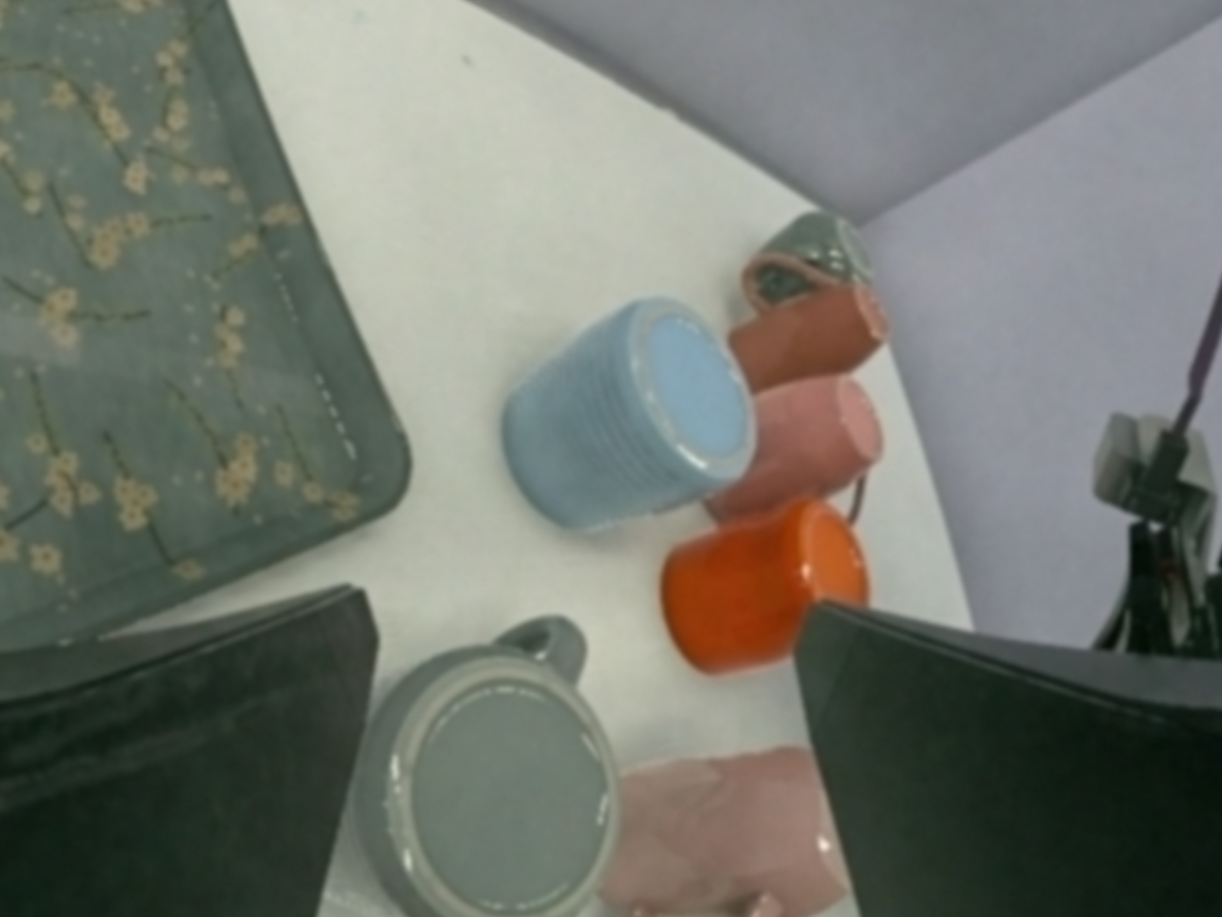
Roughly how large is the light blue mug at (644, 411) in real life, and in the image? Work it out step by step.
Real span ≈ 12.5 cm
Endpoints: (513, 477), (738, 364)
Apparent span = √((738 − 513)² + (477 − 364)²) = 252 px
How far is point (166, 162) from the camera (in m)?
0.318
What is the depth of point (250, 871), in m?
0.055
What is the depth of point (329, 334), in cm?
33.3
